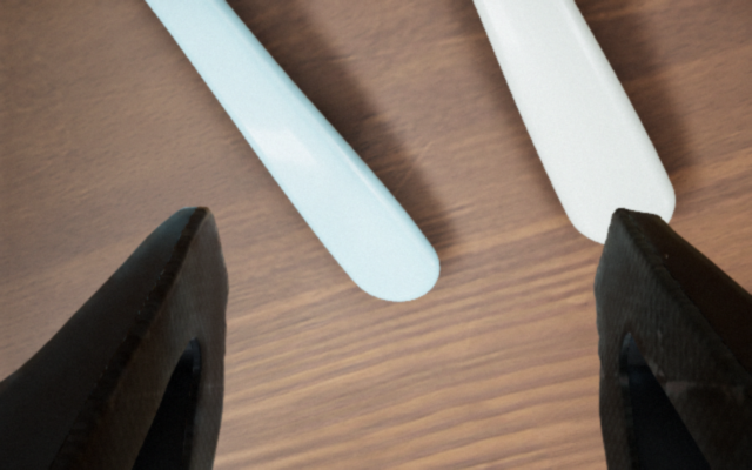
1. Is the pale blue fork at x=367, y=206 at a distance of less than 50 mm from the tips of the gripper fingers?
Nope
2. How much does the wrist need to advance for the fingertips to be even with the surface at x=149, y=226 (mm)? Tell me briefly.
74 mm or so.
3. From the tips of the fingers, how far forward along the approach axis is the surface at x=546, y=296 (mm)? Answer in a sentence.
That'd be 64 mm.
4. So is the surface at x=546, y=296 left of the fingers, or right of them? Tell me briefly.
Going by the photo, right.
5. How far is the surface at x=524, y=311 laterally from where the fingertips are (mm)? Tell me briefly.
Roughly 32 mm right for the surface at x=524, y=311.
